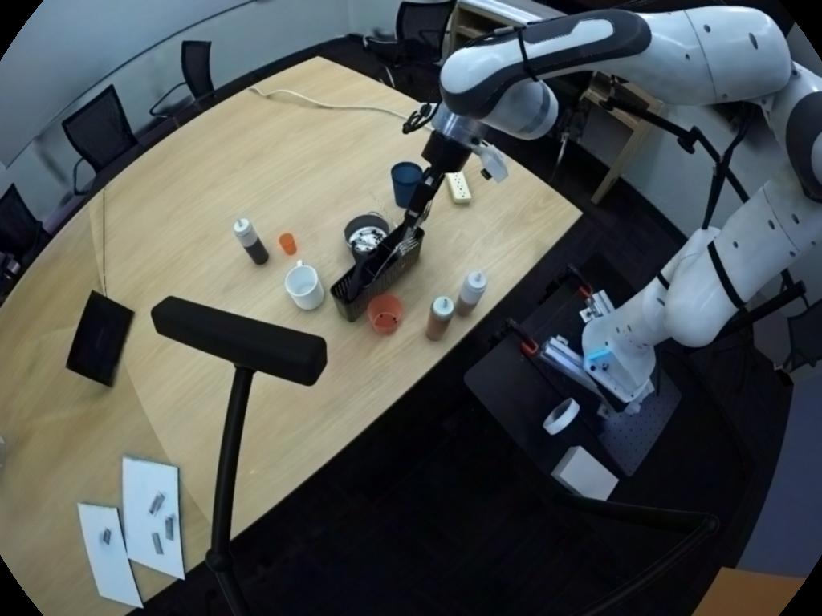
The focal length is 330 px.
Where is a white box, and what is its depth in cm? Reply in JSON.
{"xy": [575, 474], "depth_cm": 59.9}
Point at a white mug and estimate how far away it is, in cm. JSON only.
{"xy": [295, 283], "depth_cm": 76.6}
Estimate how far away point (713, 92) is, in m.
0.177
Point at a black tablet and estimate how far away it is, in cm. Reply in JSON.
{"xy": [91, 351], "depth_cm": 61.2}
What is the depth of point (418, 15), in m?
1.534
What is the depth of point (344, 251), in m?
0.853
